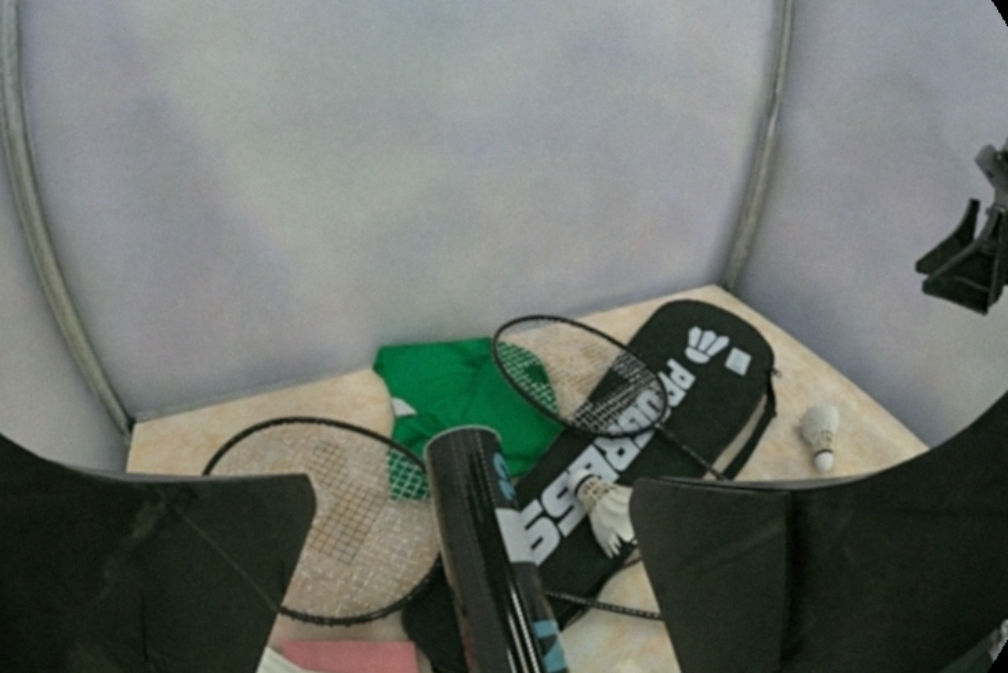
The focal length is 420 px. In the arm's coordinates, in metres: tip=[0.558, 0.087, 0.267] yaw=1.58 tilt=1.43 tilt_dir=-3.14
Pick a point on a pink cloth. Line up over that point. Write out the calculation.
Pink cloth: pixel (329, 655)
Spot straight below the gripper: (459, 666)
Error right in the image ≈ -0.103 m
Error up in the image ≈ 0.002 m
Image right, in the arm's axes = (cos(yaw), sin(yaw)) = (cos(1.58), sin(1.58)) = (-0.009, 1.000)
Image up, in the arm's axes = (-sin(yaw), cos(yaw)) = (-1.000, -0.009)
Move = error right × image right + error up × image up = -0.103 × (-0.009, 1.000) + 0.002 × (-1.000, -0.009) = (-0.001, -0.103) m
New position = tip + move = (0.558, 0.087) + (-0.001, -0.103) = (0.557, -0.016) m
Distance to move = √((-0.001)² + (-0.103)²) = 0.103 m
Lined up to begin with (within 0.02 m)? 0.103 ≥ 0.02, so no
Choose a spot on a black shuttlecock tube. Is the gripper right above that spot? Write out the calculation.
Black shuttlecock tube: pixel (479, 539)
Spot straight below the gripper: (459, 666)
Error right in the image ≈ 0.011 m
Error up in the image ≈ 0.074 m
Image right, in the arm's axes = (cos(yaw), sin(yaw)) = (cos(1.58), sin(1.58)) = (-0.009, 1.000)
Image up, in the arm's axes = (-sin(yaw), cos(yaw)) = (-1.000, -0.009)
Move = error right × image right + error up × image up = 0.011 × (-0.009, 1.000) + 0.074 × (-1.000, -0.009) = (-0.074, 0.010) m
New position = tip + move = (0.558, 0.087) + (-0.074, 0.010) = (0.484, 0.097) m
Distance to move = √((-0.074)² + 0.010²) = 0.075 m
Lined up (within 0.02 m)? 0.075 ≥ 0.02, so no
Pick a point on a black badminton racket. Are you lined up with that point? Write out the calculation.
Black badminton racket: pixel (258, 426)
Spot straight below the gripper: (459, 666)
Error right in the image ≈ -0.214 m
Error up in the image ≈ 0.205 m
Image right, in the arm's axes = (cos(yaw), sin(yaw)) = (cos(1.58), sin(1.58)) = (-0.009, 1.000)
Image up, in the arm's axes = (-sin(yaw), cos(yaw)) = (-1.000, -0.009)
Move = error right × image right + error up × image up = -0.214 × (-0.009, 1.000) + 0.205 × (-1.000, -0.009) = (-0.203, -0.216) m
New position = tip + move = (0.558, 0.087) + (-0.203, -0.216) = (0.355, -0.129) m
Distance to move = √((-0.203)² + (-0.216)²) = 0.296 m
Lined up (within 0.02 m)? 0.296 ≥ 0.02, so no
